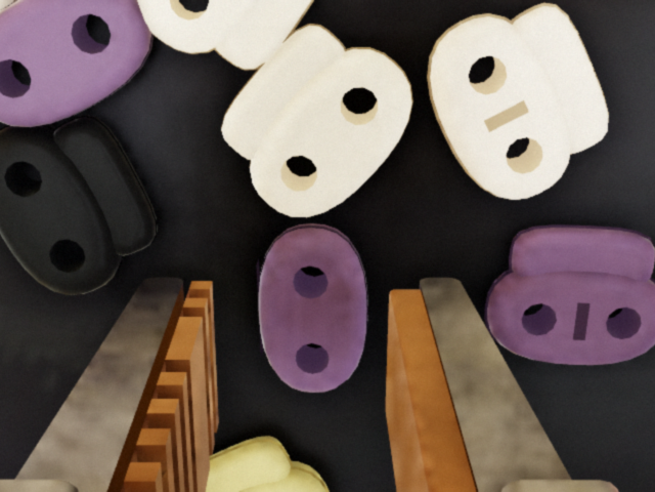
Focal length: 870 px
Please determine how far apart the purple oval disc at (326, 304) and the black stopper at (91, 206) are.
27 millimeters
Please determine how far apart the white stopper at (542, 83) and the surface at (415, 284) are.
27 millimeters
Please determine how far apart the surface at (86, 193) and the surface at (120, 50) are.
16 millimeters
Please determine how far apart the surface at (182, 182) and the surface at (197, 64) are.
13 millimeters
